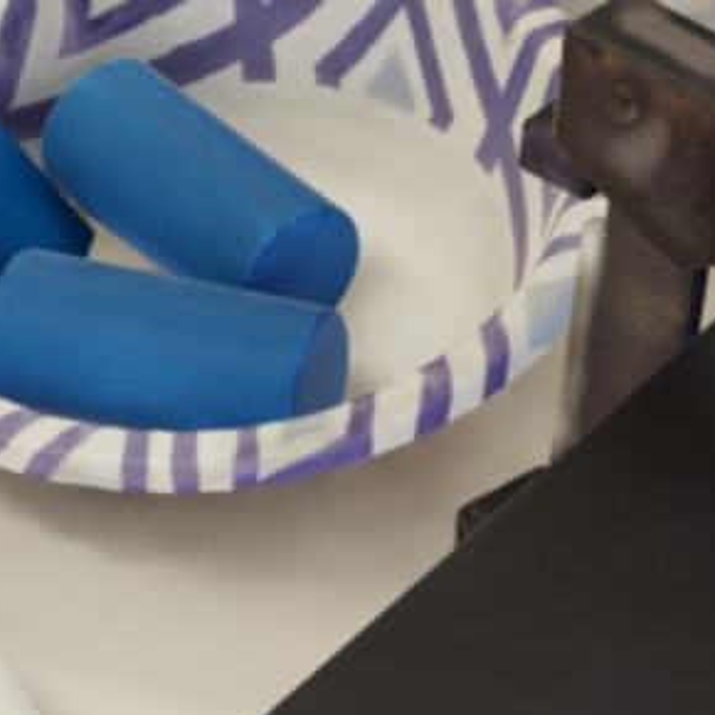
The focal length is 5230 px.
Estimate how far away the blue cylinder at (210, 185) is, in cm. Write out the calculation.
Physical size ≈ 2.9 cm
Opposite edges: (152, 263), (246, 138)
Apparent size = √((246 − 152)² + (263 − 138)²) = 156 px
Distance from the camera = focal length × physical size / apparent size = 5230 × 2.9 / 156 = 97.2 cm
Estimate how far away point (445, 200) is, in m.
0.980
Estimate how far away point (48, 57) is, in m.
0.989
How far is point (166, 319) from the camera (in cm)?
92.6
